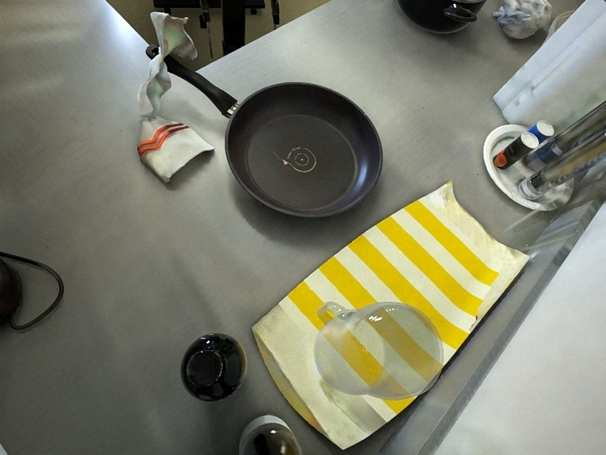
Query: Give the depth of the dark frying pan located at (x=316, y=159) relative to the camera.
A) 35.7 cm B) 72.6 cm
Result: B
Query: Please determine how far apart the dark frying pan located at (x=316, y=159) and the surface at (x=251, y=160) are.
A) 29.1 cm B) 61.4 cm C) 13.8 cm D) 129.6 cm
Result: C
Query: From the camera, how far is the clear container located at (x=371, y=353)?
A) 65.3 cm B) 38.3 cm
Result: B
Query: Compute the norm of the vector from the clear container located at (x=371, y=353) to the white towel located at (x=155, y=142).
A) 53.5 cm B) 24.4 cm
Result: A
Query: Find the distance between the dark wine bottle located at (x=202, y=360) and the camera.
A) 13.8 cm B) 28.2 cm
Result: B
Query: Can you tell me whether the surface at (x=52, y=355) or the surface at (x=398, y=174) is closer to the camera?
A) the surface at (x=52, y=355) B) the surface at (x=398, y=174)
Result: A
Query: What depth does the camera see the surface at (x=44, y=223) at?
A) 58.9 cm B) 120.8 cm
Result: A
